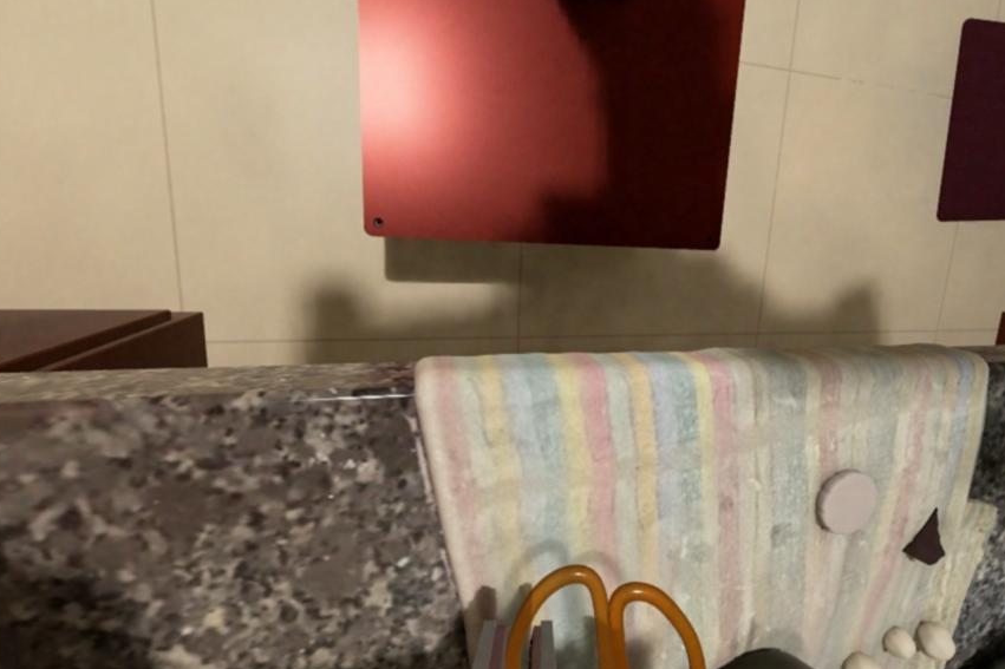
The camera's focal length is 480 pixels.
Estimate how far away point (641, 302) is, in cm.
107.2
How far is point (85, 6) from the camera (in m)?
0.723
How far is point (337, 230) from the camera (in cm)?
87.5
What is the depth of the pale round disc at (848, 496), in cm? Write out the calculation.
Real span ≈ 3.1 cm
Edge pixels: (829, 530), (863, 471)
Span in pixels = √((863 − 829)² + (530 − 471)²) = 68 px
Depth = focal length × real span ÷ span in pixels = 480 × 3.1 ÷ 68 = 21.9 cm
